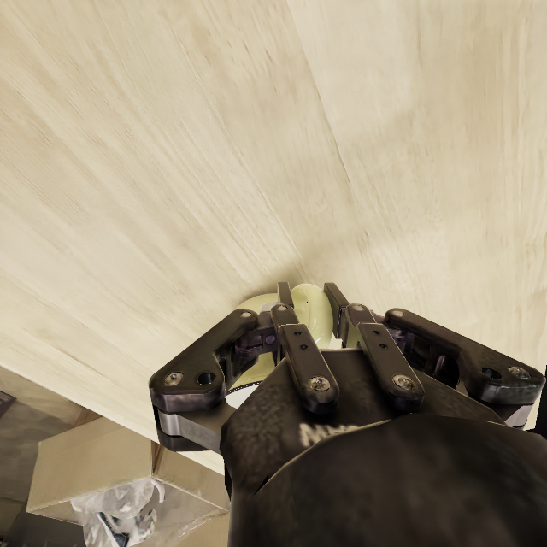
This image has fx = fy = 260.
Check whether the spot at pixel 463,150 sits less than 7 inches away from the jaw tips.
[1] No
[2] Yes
2
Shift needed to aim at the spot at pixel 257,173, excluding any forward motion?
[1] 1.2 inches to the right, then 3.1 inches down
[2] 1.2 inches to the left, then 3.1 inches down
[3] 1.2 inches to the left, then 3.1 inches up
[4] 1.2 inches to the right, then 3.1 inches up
3
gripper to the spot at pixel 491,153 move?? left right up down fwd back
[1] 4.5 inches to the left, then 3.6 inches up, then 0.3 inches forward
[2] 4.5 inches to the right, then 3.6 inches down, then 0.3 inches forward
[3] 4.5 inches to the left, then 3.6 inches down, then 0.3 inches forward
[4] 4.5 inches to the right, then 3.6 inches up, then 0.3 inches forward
4
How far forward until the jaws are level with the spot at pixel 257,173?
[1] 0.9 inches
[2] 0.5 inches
2
